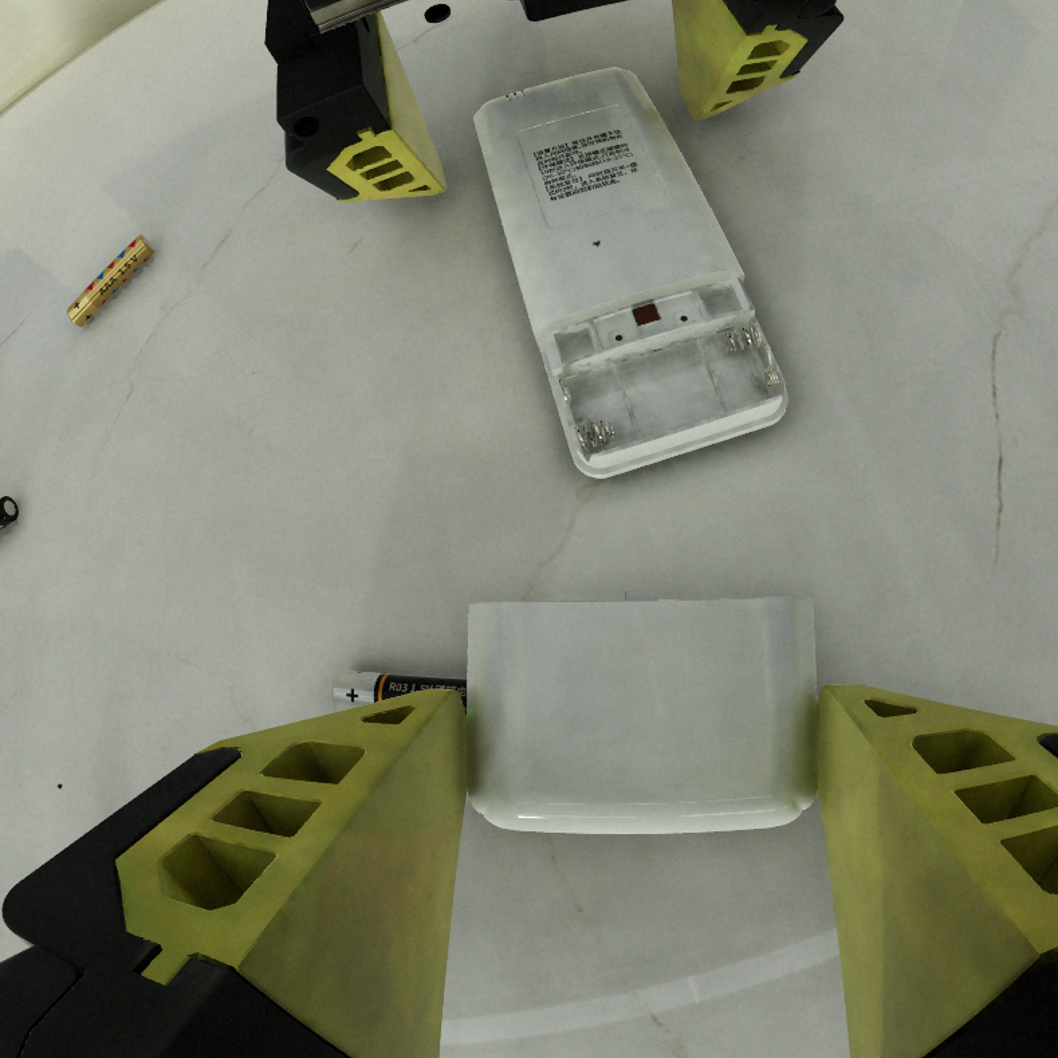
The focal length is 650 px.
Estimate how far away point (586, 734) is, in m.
0.088
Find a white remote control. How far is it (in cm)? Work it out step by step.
Position in the image: (680, 305)
Opposite edges: (523, 297), (723, 233)
Span in the image = sqrt((723 - 523)^2 + (297 - 233)^2) = 210 px
Physical span: about 5.3 cm
Distance = focal length * physical span / span in the image = 650 * 5.3 / 210 = 16.4 cm
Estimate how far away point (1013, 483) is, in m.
0.148
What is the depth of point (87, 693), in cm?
14.4
